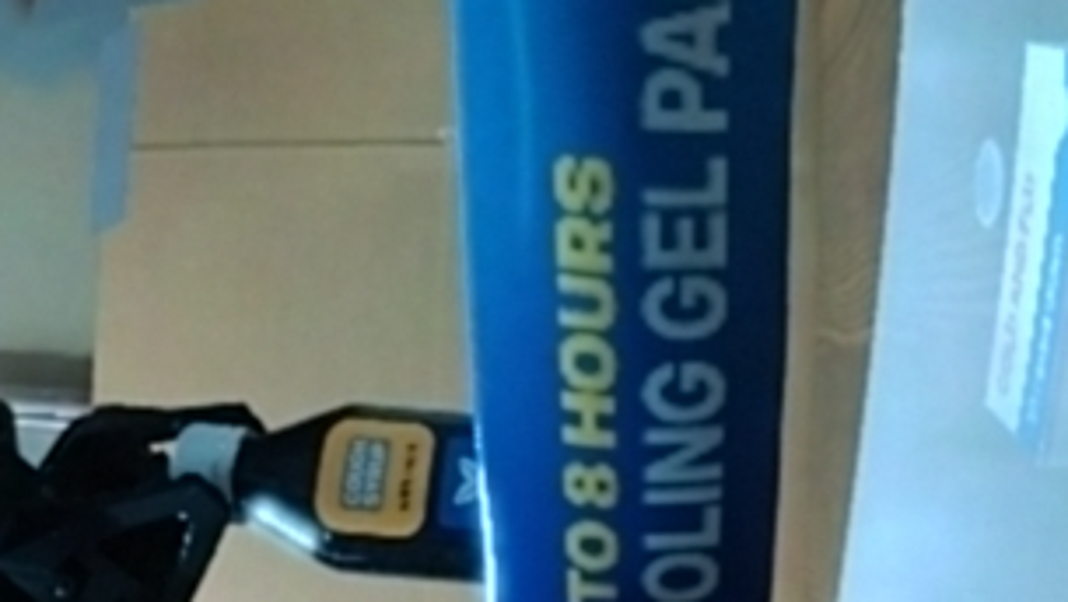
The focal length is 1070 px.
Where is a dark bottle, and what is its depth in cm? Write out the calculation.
Location: (379, 502)
Edge pixels: (346, 573), (359, 402)
Apparent size = √((359 - 346)² + (573 - 402)²) = 171 px
Real size ≈ 5.0 cm
Depth = focal length × real size / apparent size = 1070 × 5.0 / 171 = 31.3 cm
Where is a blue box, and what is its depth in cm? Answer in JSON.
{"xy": [597, 264], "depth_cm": 6.5}
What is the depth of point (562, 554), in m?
0.073
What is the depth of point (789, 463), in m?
0.814
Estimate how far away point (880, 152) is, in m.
0.614
